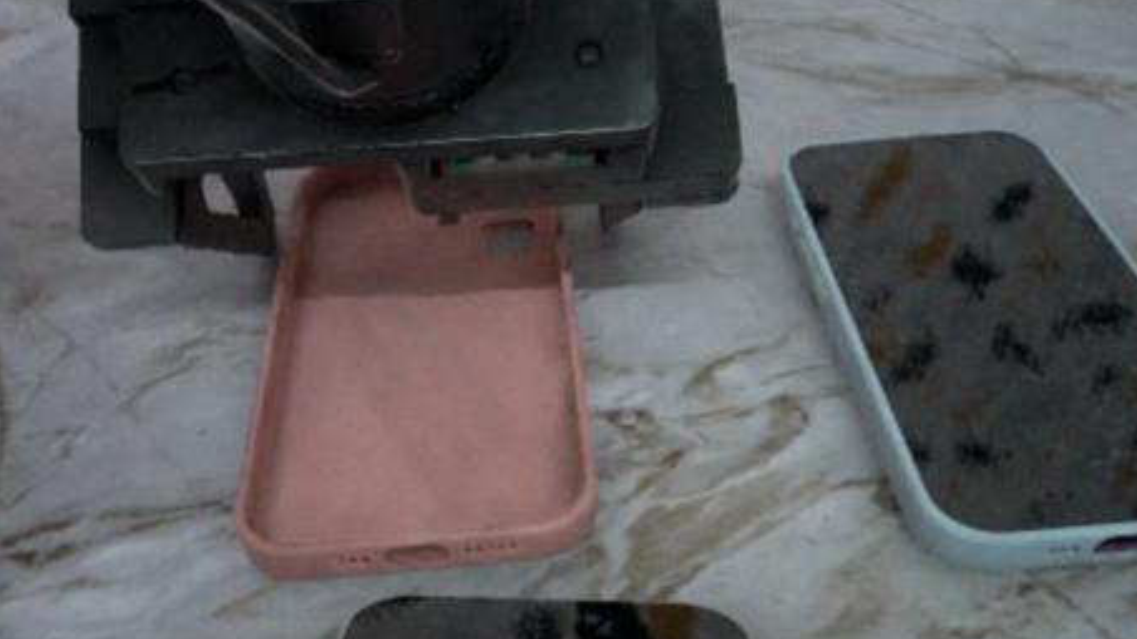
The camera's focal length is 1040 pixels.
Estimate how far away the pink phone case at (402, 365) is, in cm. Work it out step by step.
Actual size: about 7.6 cm
Edges: (256, 379), (580, 349)
Size in the image = sqrt((580 - 256)^2 + (379 - 349)^2) = 325 px
Distance from the camera = focal length * actual size / size in the image = 1040 * 7.6 / 325 = 24.3 cm
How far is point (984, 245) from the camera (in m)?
0.259
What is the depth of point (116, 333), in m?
0.273
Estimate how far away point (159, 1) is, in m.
0.198
